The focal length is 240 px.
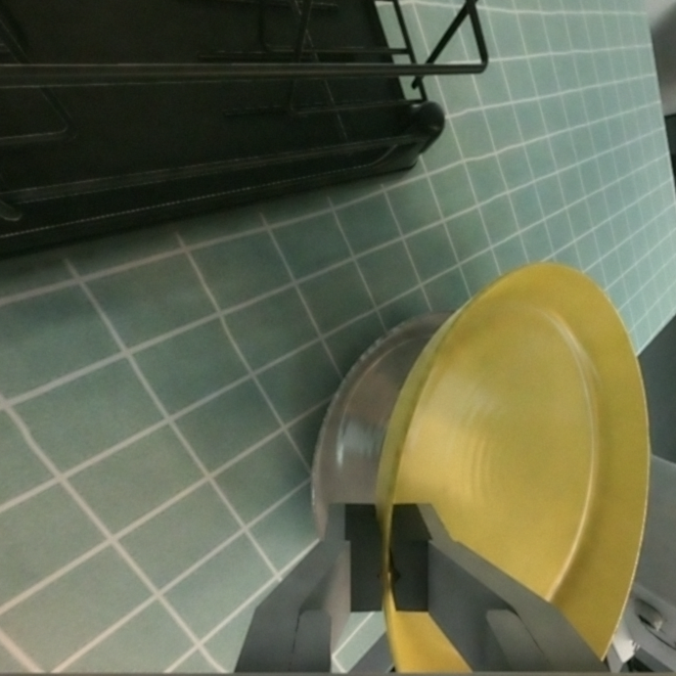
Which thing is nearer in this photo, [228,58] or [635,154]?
[228,58]

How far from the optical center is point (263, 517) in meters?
0.148

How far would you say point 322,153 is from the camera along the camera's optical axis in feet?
0.428

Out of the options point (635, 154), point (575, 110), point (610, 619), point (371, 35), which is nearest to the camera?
point (610, 619)

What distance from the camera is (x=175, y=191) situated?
128 millimetres

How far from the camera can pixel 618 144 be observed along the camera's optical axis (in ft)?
1.101

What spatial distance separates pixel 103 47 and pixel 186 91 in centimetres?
3.3

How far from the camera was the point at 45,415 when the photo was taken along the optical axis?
0.379ft

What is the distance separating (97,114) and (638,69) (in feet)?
2.242

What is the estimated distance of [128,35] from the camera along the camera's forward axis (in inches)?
4.87

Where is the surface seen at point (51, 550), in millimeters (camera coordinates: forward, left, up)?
(114, 134, -101)

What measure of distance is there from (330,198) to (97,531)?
231mm

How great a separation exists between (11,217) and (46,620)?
0.581ft

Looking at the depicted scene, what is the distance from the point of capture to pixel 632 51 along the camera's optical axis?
14.05 inches

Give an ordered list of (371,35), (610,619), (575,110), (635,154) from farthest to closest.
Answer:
(635,154)
(575,110)
(371,35)
(610,619)

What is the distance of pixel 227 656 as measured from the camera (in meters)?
0.138

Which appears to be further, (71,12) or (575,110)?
(575,110)

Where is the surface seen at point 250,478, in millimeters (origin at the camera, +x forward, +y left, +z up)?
(146, 53, -87)

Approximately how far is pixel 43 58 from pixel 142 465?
189mm

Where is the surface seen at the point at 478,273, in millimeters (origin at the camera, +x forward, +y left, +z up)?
(225, -134, 59)

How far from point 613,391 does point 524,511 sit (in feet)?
0.310

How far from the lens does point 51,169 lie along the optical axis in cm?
11.1
